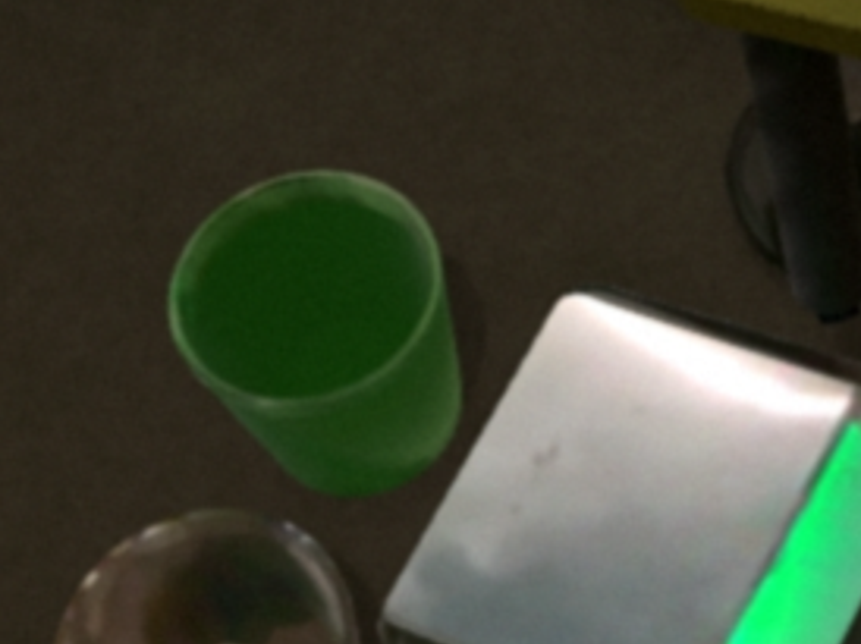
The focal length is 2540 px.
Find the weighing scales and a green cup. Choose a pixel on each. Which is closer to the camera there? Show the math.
Weighing scales: pixel (793, 516), depth ~ 71.1 cm
Green cup: pixel (366, 356), depth ~ 81.6 cm
Compare the depths: 71.1 < 81.6
Answer: weighing scales
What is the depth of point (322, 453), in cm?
76.4
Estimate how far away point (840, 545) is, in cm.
70.4
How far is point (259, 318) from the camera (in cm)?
80.0
